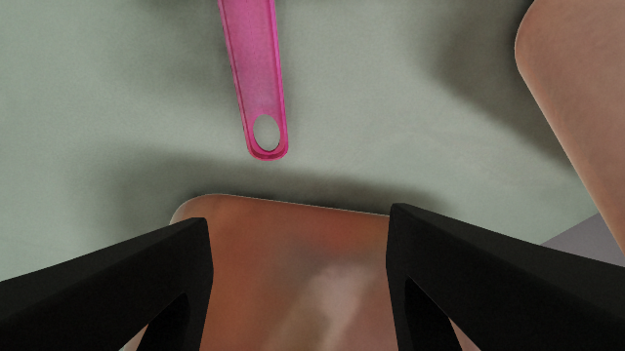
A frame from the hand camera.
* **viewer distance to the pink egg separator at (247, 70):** 18.0 cm
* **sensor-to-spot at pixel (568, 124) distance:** 13.2 cm
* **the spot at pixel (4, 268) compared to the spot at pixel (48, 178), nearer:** the spot at pixel (48, 178)
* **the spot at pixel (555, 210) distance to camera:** 28.0 cm
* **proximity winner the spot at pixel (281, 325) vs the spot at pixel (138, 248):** the spot at pixel (138, 248)
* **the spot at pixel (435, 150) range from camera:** 22.8 cm
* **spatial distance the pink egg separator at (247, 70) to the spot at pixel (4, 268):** 26.0 cm
